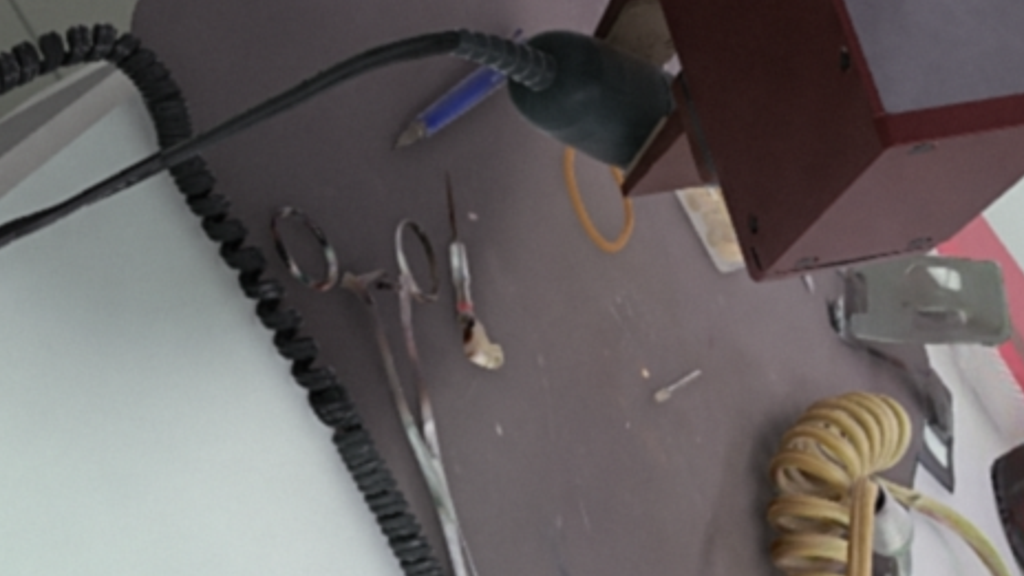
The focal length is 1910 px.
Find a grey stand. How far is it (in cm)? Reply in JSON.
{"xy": [961, 305], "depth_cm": 89.9}
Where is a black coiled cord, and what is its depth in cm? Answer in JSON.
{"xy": [166, 111], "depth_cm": 51.9}
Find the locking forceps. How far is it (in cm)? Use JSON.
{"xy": [440, 491], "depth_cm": 55.4}
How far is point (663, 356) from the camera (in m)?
0.725
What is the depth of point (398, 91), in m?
0.648
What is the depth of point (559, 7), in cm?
79.2
